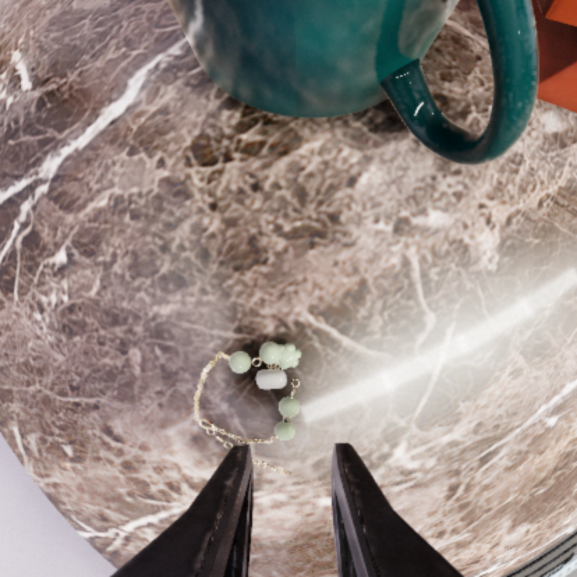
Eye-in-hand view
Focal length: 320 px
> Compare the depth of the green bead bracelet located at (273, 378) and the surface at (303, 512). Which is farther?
surface at (303, 512)
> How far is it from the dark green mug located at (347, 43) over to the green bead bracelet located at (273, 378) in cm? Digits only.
10.3
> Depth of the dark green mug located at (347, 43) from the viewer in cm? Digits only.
5.5
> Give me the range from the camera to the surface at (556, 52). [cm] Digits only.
6.4
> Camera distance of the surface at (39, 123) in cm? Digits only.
10.3
